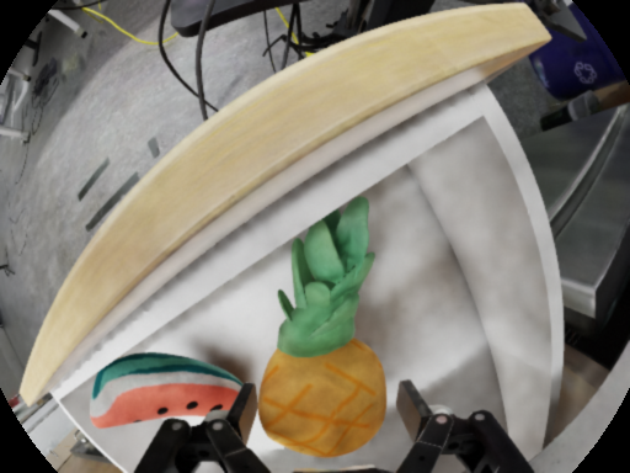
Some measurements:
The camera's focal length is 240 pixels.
the pineapple plush toy @ (320, 363)-the spot at pixel (223, 37) closer to camera: pineapple plush toy @ (320, 363)
3D dist the pineapple plush toy @ (320, 363) to the spot at pixel (81, 224) (centimetres): 151
camera-to-spot at pixel (434, 430) distance (centimetres): 7
depth of the spot at pixel (533, 213) (centimetres): 7
the spot at pixel (213, 47) camera depth (centimetres): 79
Euclidean distance the spot at pixel (223, 37) to the spot at pixel (106, 148) (centimetres): 79
estimated depth of the spot at pixel (81, 224) (centimetres): 88
